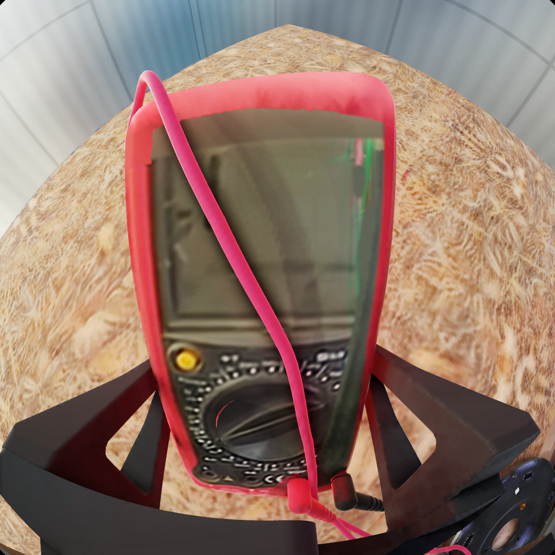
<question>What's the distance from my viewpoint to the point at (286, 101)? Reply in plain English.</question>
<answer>The camera is 6.0 cm from the point at (286, 101).</answer>
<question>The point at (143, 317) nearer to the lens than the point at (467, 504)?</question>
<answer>Nope</answer>
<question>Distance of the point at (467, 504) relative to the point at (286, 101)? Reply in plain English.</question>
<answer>approx 11.3 cm</answer>
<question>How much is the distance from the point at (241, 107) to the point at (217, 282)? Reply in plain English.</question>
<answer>Straight line: 4.7 cm.</answer>
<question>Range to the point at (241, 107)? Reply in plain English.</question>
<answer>The camera is 6.0 cm from the point at (241, 107).</answer>
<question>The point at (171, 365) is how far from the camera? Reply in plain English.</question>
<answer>7.7 cm.</answer>
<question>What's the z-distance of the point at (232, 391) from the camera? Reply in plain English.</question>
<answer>Estimated at 7.9 cm.</answer>
